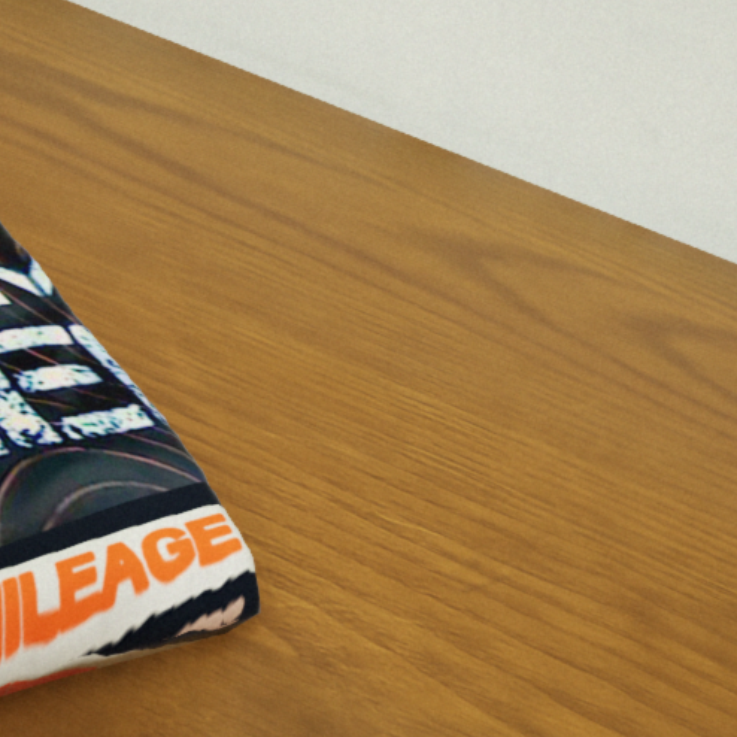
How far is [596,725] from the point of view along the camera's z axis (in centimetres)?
34.1

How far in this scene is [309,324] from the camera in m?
0.458

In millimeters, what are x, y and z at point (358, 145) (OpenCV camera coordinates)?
(-5, -105, 596)

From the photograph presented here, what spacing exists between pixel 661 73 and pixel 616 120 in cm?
2.9

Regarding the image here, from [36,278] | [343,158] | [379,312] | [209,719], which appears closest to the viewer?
[209,719]

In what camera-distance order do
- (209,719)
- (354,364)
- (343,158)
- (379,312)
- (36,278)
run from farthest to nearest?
(343,158)
(379,312)
(354,364)
(36,278)
(209,719)

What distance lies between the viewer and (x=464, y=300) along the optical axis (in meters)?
0.508

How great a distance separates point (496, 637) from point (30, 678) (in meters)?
0.136

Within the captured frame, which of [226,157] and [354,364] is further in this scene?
[226,157]

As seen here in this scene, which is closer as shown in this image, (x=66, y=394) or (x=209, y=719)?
(x=209, y=719)

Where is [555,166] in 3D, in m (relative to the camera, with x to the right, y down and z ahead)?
(0.090, -0.097, 0.617)

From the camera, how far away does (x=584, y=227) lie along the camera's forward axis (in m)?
0.601

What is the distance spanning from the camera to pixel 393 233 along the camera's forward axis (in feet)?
1.757

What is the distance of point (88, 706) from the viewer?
292 mm

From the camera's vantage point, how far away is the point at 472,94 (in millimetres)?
608

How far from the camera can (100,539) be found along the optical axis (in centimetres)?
28.9

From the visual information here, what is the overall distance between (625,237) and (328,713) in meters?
0.354

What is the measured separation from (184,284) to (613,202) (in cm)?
25.5

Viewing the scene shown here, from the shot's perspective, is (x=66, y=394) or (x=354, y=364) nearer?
(x=66, y=394)

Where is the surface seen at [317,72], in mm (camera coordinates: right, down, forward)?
(-25, -144, 618)

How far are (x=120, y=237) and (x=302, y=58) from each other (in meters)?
0.193

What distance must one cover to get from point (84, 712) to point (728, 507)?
0.253m

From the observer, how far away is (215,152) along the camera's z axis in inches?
21.40
